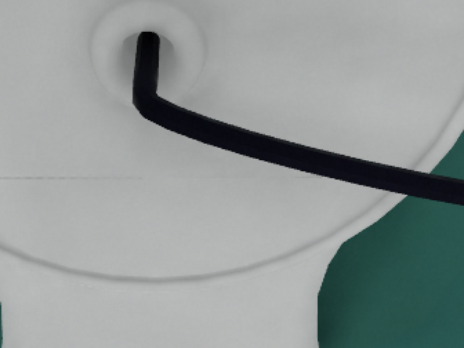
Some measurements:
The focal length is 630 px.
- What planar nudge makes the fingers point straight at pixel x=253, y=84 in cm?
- Relative to where the gripper currently aims, pixel x=253, y=84 lies 1.2 centimetres right and 3.7 centimetres up.
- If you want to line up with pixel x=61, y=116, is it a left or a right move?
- To center on pixel x=61, y=116, the arm must translate left.
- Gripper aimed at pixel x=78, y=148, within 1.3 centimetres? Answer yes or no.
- No
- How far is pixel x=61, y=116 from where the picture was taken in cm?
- The camera is separated from pixel x=61, y=116 by 9.0 centimetres.
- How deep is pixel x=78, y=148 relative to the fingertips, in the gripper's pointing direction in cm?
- Along where the gripper points, the separation between its tips and pixel x=78, y=148 is 0.9 centimetres.
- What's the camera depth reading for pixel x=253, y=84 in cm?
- Along the camera's viewing axis, pixel x=253, y=84 is 8.7 centimetres out.
